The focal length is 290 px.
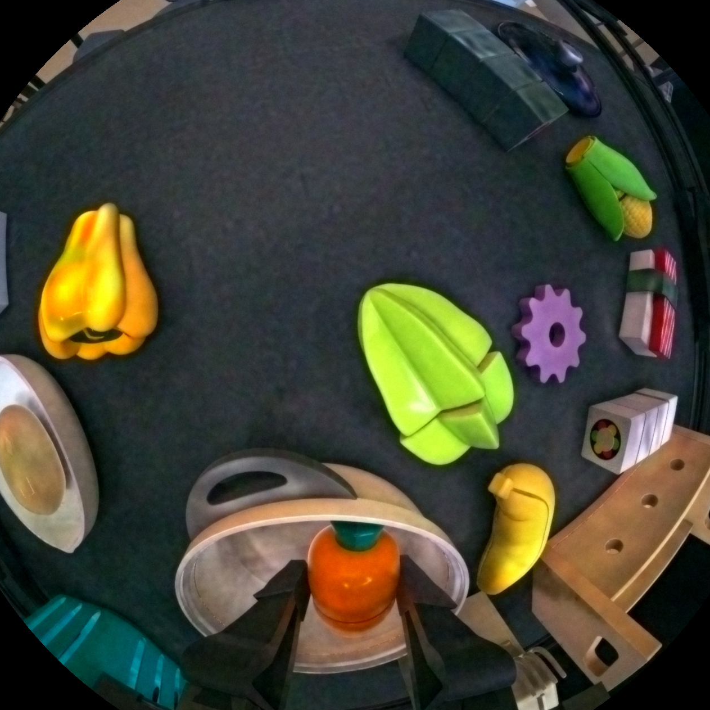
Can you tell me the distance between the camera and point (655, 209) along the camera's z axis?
6.00 inches

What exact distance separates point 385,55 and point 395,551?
25.3 cm

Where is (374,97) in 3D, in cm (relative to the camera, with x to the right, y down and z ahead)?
(1.0, -13.6, 11.3)

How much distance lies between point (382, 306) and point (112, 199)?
150 mm

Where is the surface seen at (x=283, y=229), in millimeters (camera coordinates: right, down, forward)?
(-31, -54, 116)

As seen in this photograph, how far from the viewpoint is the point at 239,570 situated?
123 millimetres

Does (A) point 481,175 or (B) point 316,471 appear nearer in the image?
(B) point 316,471

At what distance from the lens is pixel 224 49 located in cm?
9.6

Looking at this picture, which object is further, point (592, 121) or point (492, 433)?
point (592, 121)

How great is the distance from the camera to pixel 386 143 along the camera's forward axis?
11.8 centimetres

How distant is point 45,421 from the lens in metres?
0.102

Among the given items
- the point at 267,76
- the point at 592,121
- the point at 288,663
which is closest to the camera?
the point at 288,663

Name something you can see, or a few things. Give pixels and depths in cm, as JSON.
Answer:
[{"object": "purple gear", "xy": [564, 348], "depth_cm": 13.2}, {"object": "orange bell pepper toy", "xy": [91, 273], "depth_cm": 6.7}, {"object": "orange carrot toy", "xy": [355, 570], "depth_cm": 8.1}, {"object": "toy sushi rice", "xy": [638, 302], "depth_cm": 13.6}, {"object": "wooden box", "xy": [566, 588], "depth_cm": 11.6}]

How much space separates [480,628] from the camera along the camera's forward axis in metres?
0.119

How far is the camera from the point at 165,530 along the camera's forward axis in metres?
0.122

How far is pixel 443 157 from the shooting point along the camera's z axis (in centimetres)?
12.2

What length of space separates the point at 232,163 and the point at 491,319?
146mm

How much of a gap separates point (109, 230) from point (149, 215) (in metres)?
0.036
